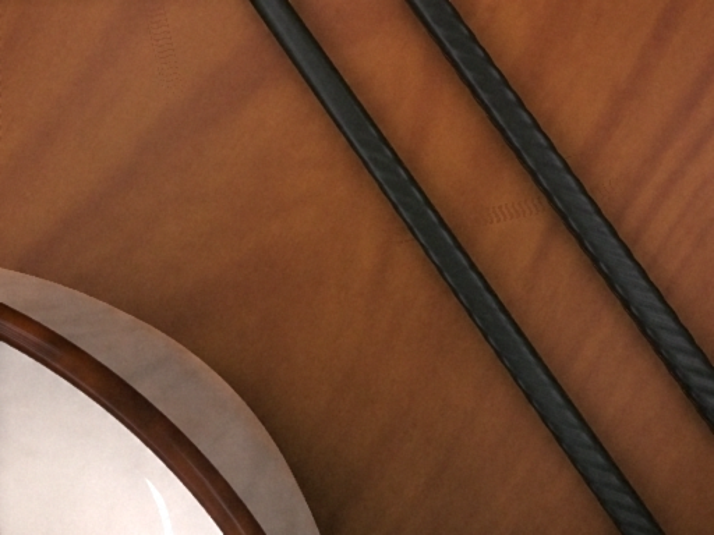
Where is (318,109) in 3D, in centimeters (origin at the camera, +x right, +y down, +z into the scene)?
(-0.6, -2.7, 13.5)

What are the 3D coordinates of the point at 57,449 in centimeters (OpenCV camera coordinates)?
(-5.0, 3.1, 13.6)

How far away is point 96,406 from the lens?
131 millimetres

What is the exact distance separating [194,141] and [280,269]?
0.087 ft

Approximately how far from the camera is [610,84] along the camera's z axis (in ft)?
0.425

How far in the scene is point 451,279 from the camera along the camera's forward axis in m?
0.129

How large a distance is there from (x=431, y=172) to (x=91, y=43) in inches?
2.44

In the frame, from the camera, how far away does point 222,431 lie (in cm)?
8.5

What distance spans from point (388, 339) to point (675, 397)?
49 mm

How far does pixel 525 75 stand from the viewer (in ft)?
0.429

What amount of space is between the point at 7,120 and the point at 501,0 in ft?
0.284

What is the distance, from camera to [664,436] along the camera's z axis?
0.135 meters

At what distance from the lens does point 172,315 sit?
0.141 m

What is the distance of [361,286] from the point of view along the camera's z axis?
137mm
